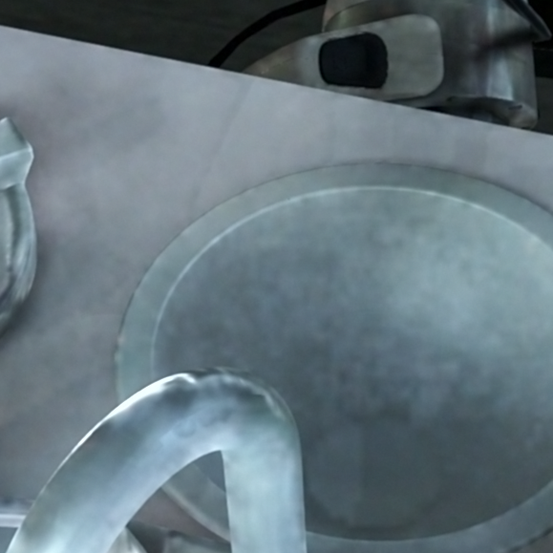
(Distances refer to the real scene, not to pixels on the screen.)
| direct distance the point at (38,34)–the point at (351,334) | 16 cm |
| the point at (35,225) observed depth | 74 cm |
| the point at (35,225) / the point at (291,282) distance | 9 cm |
| sensor-to-point at (291,282) distance | 76 cm |
| spatial distance the point at (402,10) to the point at (544,239) | 20 cm |
| the point at (351,334) distance from viewpoint | 77 cm |
| nearer the camera, the point at (544,239) or the point at (402,10) | The point at (544,239) |
